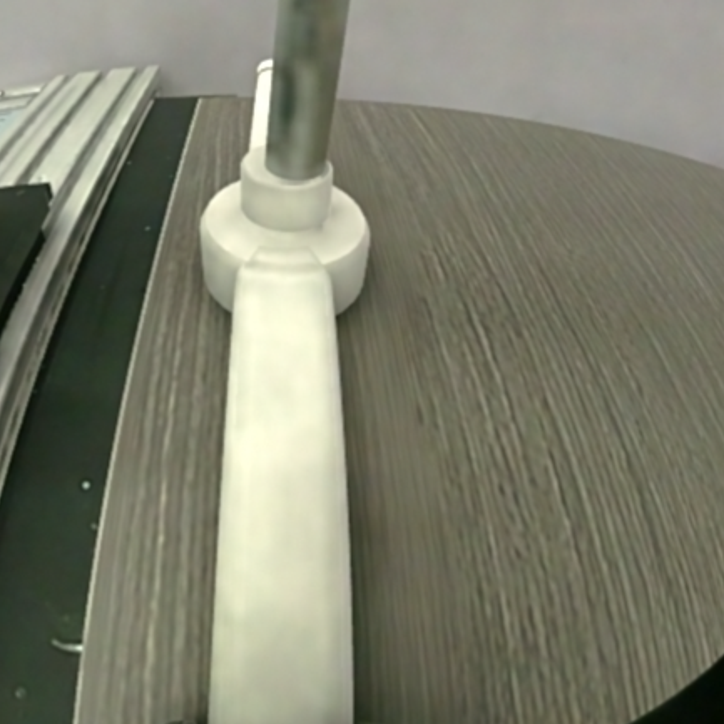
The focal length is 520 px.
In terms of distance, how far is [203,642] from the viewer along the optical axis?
10.3cm

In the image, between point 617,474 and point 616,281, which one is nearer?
point 617,474

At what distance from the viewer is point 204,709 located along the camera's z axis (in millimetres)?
93

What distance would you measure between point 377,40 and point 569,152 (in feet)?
0.561

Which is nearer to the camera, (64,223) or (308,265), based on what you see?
(308,265)

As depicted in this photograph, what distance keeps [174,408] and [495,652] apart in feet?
0.364

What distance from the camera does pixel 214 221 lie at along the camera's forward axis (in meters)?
0.160

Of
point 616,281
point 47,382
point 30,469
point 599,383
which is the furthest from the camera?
point 616,281

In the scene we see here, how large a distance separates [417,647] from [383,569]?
0.072ft

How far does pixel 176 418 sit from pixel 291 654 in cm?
8.0

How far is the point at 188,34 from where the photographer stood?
0.320 m

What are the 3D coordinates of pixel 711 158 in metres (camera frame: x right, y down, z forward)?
(0.400, -0.216, 0.456)

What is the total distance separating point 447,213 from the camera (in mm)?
229

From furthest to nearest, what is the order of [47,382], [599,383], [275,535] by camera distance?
[599,383]
[47,382]
[275,535]

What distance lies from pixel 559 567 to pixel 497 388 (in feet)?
0.200

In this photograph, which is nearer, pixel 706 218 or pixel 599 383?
pixel 599 383

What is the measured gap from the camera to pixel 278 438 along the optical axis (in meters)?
0.112

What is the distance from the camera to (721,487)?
154 mm

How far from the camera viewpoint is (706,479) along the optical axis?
15.5 cm

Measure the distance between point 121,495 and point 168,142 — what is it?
8.87 inches

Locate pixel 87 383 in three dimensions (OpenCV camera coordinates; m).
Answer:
(-0.091, 0.008, 0.155)

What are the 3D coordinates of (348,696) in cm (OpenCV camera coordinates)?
(0.0, 6.3, 8.3)

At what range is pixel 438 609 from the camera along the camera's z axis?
118mm
